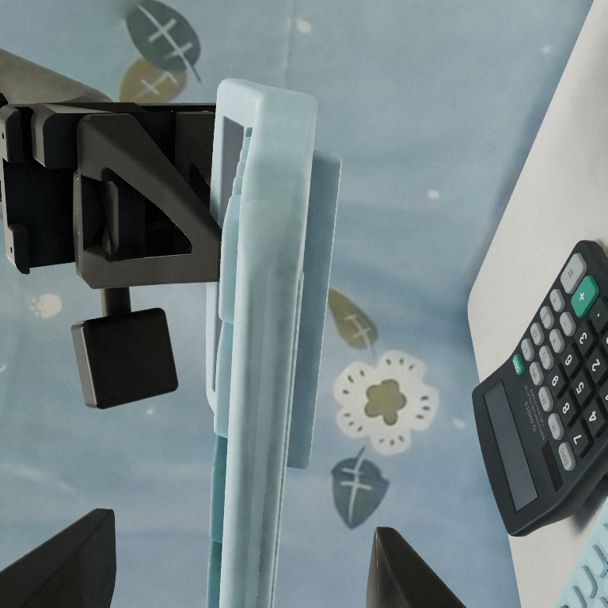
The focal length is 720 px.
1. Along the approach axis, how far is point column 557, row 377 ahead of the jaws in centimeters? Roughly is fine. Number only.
29
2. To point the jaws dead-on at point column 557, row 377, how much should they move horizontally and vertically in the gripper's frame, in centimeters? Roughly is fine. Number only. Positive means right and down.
[+16, +12]
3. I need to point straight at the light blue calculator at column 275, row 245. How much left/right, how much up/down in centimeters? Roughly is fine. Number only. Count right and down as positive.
[+1, -5]
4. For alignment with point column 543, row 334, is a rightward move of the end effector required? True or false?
true
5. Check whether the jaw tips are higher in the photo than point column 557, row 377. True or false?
false
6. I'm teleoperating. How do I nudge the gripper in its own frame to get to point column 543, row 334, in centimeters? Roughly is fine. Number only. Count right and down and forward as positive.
[+16, +11, +32]
